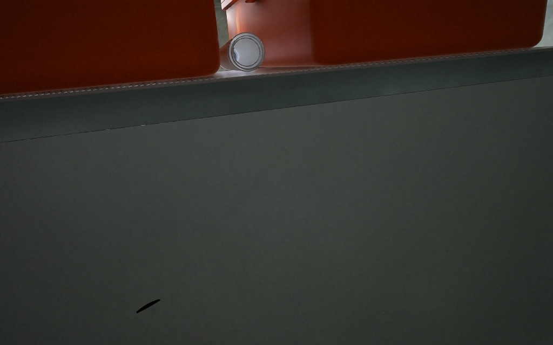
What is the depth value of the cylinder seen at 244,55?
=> 21.7 in
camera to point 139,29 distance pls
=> 12.8 in
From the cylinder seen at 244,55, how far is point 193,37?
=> 8.7 in
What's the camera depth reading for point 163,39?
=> 13.1 in
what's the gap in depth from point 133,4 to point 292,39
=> 5.4 in
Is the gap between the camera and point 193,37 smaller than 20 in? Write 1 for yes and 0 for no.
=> 1
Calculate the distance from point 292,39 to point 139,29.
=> 7.8 in
